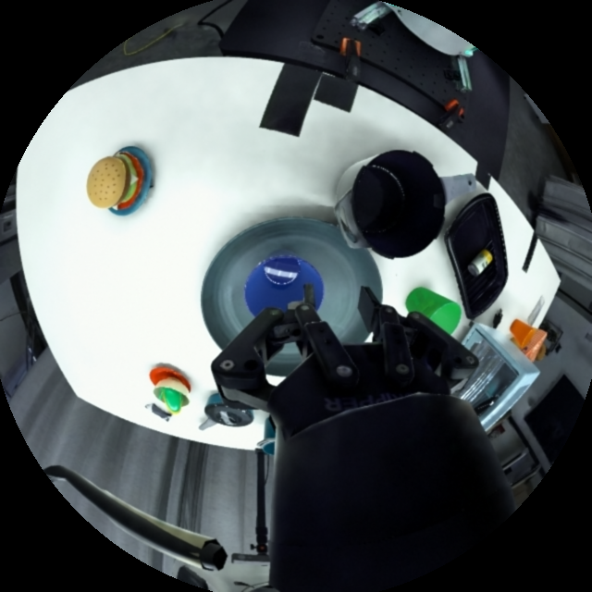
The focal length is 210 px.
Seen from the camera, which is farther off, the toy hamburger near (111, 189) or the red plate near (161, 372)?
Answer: the red plate
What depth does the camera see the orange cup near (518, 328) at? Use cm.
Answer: roughly 38.8 cm
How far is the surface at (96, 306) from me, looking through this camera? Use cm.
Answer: roughly 28.0 cm
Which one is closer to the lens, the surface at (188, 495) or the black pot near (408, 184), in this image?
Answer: the black pot near (408, 184)
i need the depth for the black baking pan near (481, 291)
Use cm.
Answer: roughly 34.0 cm
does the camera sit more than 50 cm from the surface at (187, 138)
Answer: nope
